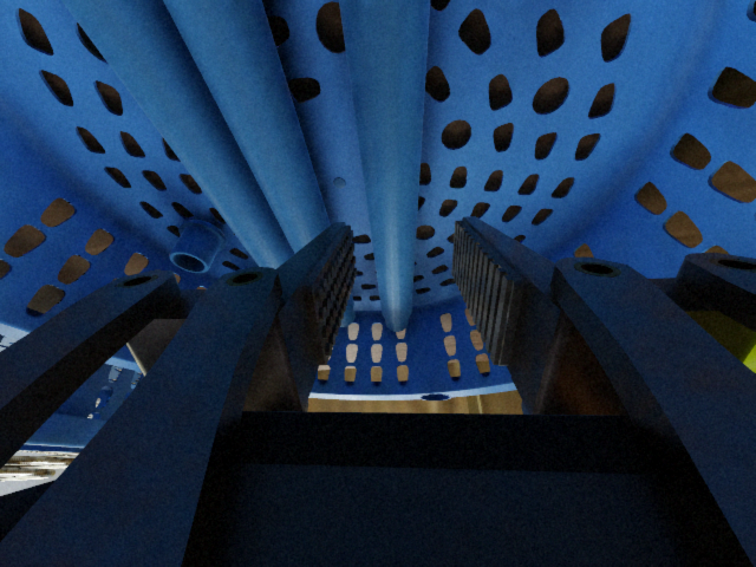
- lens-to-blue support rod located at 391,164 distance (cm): 8.9
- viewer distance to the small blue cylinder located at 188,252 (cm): 12.8
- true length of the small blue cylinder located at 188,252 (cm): 2.7
